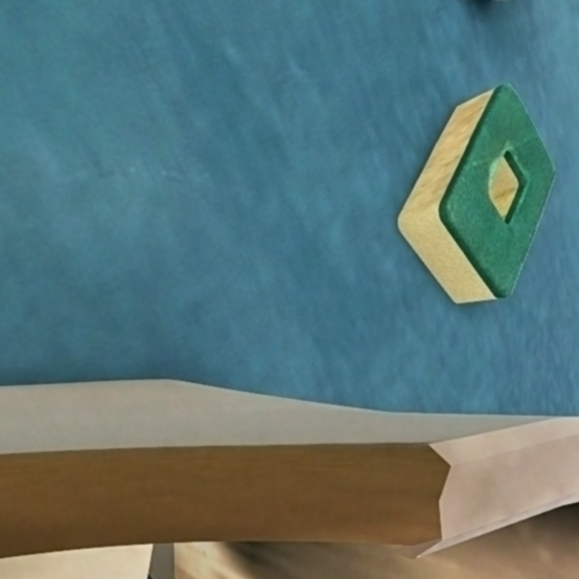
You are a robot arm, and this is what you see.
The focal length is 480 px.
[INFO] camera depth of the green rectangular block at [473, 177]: 27.6 cm
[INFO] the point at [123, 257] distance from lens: 17.2 cm
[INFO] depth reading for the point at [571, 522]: 8.2 cm
